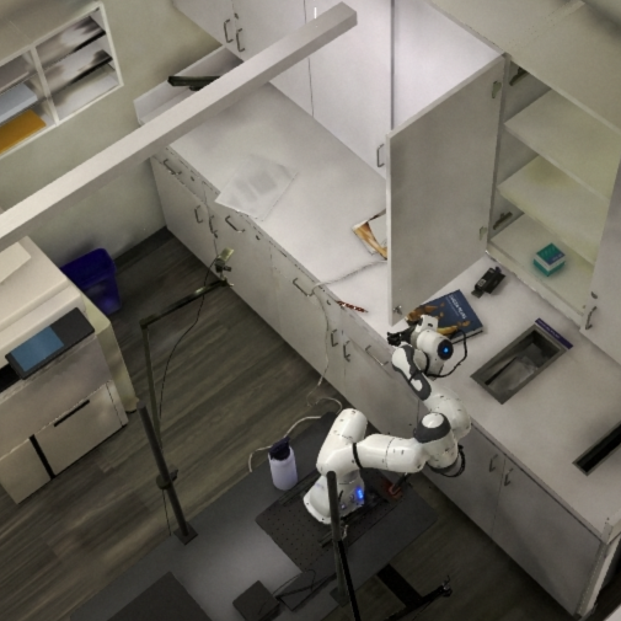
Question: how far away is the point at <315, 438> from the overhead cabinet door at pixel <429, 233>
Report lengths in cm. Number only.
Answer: 106

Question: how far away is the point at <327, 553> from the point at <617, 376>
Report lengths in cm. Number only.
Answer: 124

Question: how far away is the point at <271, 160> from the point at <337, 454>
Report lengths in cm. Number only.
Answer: 165

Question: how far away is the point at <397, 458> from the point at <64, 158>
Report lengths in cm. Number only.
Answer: 219

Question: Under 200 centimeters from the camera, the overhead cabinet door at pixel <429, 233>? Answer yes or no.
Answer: No.

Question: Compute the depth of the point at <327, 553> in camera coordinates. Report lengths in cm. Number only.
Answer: 400

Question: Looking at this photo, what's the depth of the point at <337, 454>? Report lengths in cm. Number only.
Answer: 374

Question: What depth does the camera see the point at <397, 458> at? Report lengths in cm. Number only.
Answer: 366

